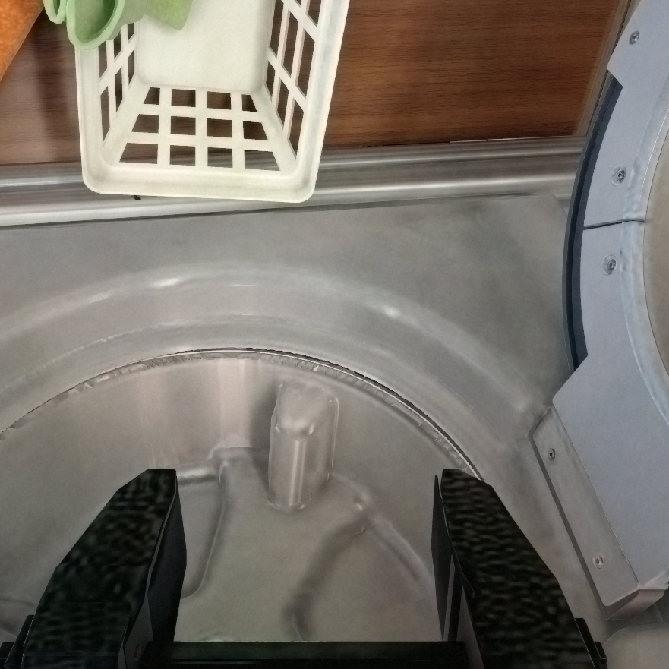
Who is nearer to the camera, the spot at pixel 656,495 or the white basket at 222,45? The spot at pixel 656,495.
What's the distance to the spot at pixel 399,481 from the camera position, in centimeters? About 34.4 centimeters.
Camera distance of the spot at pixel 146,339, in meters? About 0.332 meters.
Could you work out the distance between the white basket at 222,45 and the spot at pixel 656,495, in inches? About 10.3 inches.
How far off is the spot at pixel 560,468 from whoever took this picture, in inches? About 10.4 inches.
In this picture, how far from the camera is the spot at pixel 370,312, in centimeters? About 32.3 centimeters.
